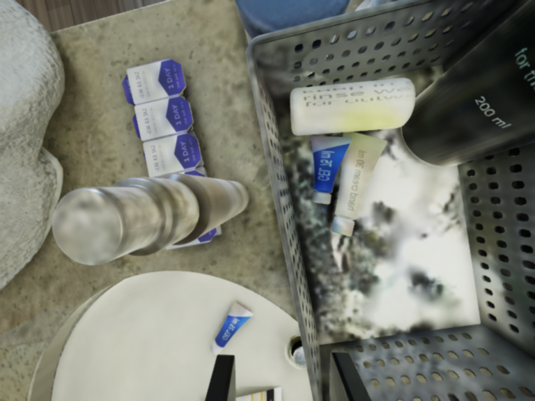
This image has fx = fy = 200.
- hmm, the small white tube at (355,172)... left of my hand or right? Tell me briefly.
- Right, I think.
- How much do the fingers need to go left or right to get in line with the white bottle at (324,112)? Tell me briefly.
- 3.1 cm right, approximately.
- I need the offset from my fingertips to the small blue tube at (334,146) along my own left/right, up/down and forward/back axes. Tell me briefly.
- It needs 4.4 cm right, 10.2 cm up and 8.2 cm forward.
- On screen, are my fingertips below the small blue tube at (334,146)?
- Yes.
